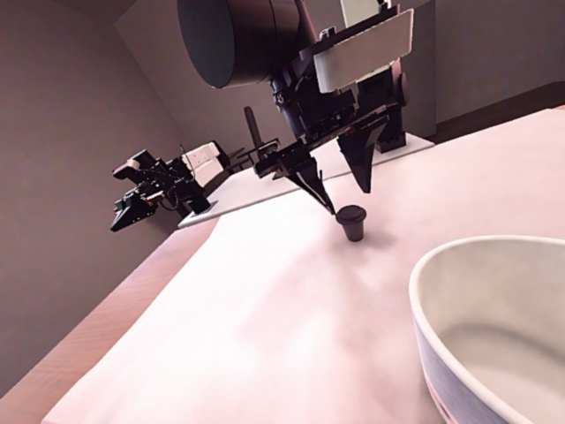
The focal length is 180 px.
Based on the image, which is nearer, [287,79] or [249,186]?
[287,79]

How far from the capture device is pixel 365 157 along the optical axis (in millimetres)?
199

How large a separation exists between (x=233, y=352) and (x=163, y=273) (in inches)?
12.13

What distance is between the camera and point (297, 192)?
0.445 metres

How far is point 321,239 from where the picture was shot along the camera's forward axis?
0.261 metres

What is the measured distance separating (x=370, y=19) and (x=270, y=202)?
0.377 metres

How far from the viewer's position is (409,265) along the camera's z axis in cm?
17.9

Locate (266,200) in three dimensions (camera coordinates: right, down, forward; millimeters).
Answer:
(-45, -30, 482)

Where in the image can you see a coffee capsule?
(350, 230)

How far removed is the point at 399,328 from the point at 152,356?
26.4 cm

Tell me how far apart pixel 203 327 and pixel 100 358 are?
0.594ft

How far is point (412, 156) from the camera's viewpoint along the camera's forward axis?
0.359 metres

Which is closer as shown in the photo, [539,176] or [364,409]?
[364,409]

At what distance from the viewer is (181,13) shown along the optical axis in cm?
12.4

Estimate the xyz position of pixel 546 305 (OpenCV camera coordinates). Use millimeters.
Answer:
(138, 49, 92)

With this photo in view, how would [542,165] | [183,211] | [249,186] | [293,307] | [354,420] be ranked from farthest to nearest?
[183,211], [249,186], [542,165], [293,307], [354,420]

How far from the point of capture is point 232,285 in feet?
0.851

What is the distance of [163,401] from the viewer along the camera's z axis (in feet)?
0.461
